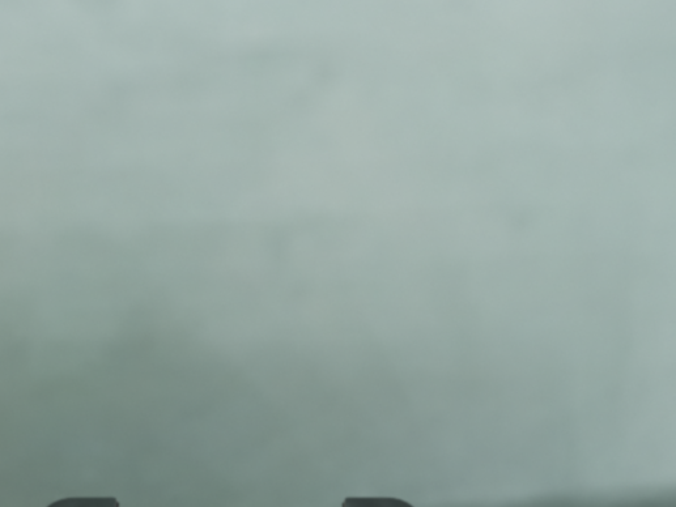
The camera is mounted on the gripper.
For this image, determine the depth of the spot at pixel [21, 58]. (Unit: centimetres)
26.4 cm.
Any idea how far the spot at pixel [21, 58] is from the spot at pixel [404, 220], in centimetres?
approx 10.3 cm
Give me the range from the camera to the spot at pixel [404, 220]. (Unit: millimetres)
I'd say 311 mm.
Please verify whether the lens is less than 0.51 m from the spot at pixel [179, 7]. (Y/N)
Y
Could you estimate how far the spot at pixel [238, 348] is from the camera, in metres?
0.329 m from the camera.
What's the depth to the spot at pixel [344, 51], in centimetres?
Maybe 27.6 cm.
